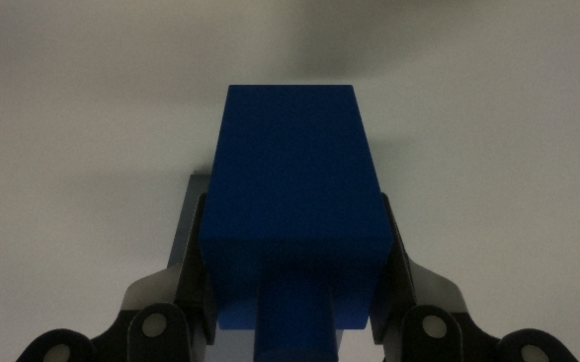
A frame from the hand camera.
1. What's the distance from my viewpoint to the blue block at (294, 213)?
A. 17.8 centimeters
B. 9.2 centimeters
B
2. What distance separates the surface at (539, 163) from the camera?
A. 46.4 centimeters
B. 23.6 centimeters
B
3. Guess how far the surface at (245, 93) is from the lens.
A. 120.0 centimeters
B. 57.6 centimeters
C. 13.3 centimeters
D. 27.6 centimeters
C
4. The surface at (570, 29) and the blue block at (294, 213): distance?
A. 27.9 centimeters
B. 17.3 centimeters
B
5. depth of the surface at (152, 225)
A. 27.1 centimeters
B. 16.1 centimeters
A
